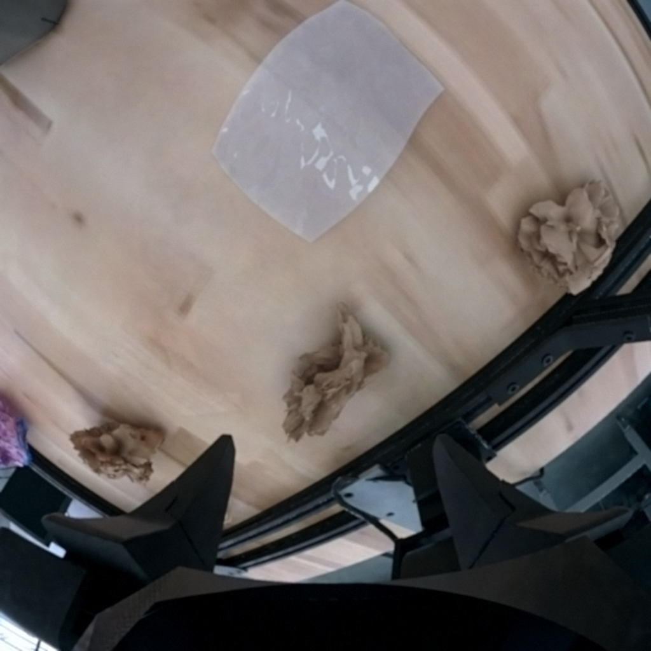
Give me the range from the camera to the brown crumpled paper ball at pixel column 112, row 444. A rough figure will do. approximately 20 centimetres
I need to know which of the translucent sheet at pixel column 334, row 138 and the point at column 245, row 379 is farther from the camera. the point at column 245, row 379
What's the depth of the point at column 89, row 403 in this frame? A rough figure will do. approximately 23 centimetres
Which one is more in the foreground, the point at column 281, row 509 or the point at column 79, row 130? the point at column 79, row 130
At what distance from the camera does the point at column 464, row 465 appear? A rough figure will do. approximately 10 centimetres
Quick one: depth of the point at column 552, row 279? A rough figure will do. approximately 16 centimetres
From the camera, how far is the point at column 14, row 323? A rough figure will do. approximately 19 centimetres
